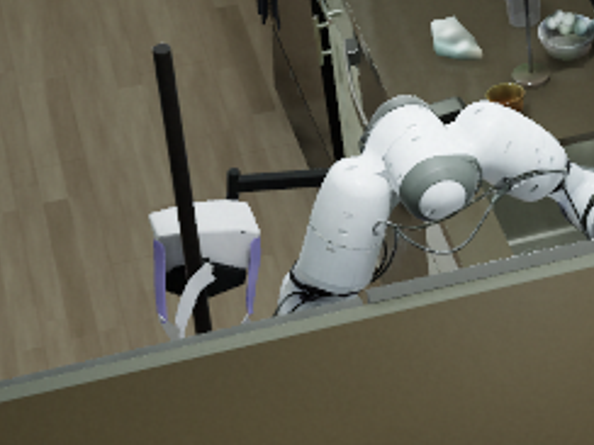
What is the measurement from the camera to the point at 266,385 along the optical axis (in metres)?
1.975

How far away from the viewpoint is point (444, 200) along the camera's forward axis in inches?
131.47

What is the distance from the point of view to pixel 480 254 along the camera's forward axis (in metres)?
4.274

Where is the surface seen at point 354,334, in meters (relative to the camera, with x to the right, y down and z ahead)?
(0.048, 0.094, 2.013)

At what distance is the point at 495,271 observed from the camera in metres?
2.057

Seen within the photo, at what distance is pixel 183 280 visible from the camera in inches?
155.71

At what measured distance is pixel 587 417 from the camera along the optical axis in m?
1.897

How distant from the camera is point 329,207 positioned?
3403 millimetres

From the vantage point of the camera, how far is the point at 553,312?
2.005 m

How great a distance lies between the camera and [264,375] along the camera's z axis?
1985 millimetres
